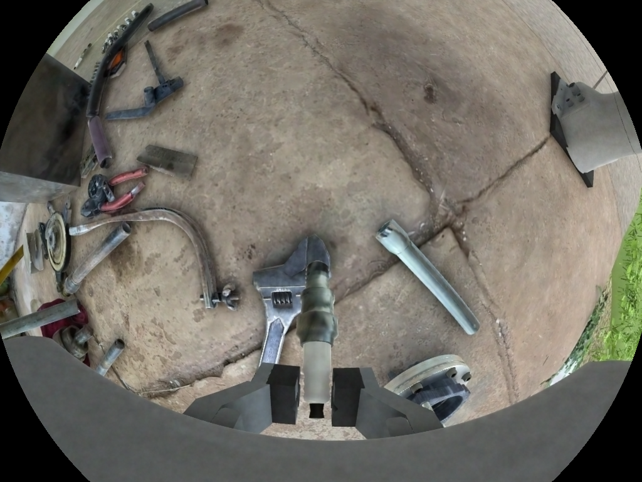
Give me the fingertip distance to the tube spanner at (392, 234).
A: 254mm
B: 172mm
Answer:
B: 172mm
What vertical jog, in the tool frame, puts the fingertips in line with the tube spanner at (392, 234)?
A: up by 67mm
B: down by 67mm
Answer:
A: up by 67mm
